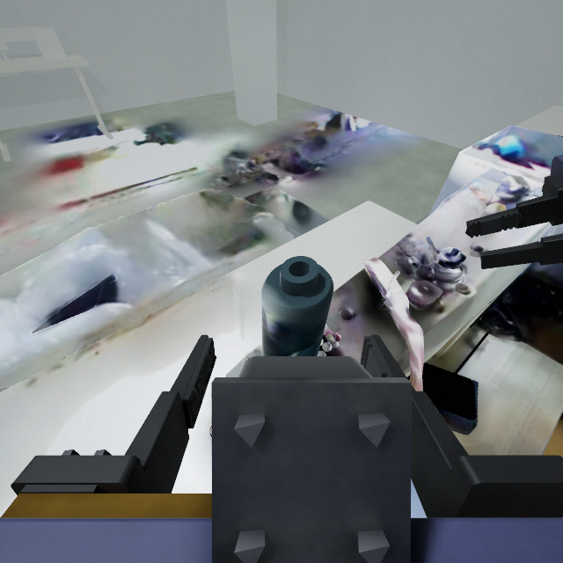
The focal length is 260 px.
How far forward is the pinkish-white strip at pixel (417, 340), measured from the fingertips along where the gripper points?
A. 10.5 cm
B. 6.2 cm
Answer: B
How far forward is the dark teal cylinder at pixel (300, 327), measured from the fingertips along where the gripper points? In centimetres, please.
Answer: 0.5 cm
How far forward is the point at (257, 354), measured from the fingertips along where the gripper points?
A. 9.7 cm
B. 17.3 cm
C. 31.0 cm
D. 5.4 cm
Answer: D
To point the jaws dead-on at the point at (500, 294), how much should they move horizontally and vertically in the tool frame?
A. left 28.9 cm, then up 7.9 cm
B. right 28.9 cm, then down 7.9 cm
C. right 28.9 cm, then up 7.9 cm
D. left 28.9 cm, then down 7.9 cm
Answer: B
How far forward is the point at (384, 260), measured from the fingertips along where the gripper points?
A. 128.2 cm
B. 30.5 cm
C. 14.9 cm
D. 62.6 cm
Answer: C
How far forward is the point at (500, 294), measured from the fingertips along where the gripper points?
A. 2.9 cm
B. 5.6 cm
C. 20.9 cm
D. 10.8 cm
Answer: C
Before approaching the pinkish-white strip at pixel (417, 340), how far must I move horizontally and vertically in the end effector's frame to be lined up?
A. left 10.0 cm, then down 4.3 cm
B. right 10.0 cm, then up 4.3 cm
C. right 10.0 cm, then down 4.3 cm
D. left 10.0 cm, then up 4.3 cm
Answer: C
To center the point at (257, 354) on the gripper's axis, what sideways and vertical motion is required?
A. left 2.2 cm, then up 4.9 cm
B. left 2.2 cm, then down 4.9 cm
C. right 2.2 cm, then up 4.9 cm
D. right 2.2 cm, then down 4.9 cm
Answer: B
